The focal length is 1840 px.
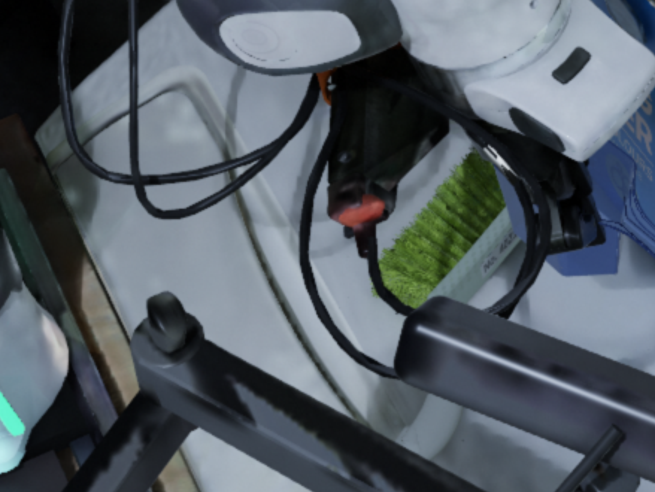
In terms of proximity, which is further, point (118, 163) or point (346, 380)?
point (118, 163)

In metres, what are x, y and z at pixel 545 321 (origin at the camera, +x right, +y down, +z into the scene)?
(0.145, 0.050, 1.223)

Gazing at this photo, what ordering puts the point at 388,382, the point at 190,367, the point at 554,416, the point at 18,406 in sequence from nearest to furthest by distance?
1. the point at 554,416
2. the point at 190,367
3. the point at 388,382
4. the point at 18,406

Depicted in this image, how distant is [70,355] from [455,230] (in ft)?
1.040

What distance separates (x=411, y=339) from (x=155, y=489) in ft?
2.290

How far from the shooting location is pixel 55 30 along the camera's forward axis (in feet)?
9.149

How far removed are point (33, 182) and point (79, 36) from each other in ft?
4.403

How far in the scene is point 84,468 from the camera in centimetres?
80.6

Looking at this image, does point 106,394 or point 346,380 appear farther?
point 106,394

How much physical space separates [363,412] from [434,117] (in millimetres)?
333

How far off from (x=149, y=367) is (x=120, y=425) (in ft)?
0.115

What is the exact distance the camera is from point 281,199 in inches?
52.37

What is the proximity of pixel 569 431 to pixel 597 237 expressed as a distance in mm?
441

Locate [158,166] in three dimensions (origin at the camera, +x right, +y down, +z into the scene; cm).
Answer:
(-12.9, -6.1, 141.5)

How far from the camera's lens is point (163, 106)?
4.718 feet

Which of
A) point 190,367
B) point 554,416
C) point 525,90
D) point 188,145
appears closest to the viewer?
point 554,416

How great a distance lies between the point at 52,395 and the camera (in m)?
1.330

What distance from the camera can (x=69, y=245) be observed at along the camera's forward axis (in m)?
1.495

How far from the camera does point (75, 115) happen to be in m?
1.493

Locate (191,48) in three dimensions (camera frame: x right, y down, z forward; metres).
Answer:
(-0.106, -0.155, 1.445)

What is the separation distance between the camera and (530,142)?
954 mm

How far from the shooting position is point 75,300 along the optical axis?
4.782 ft
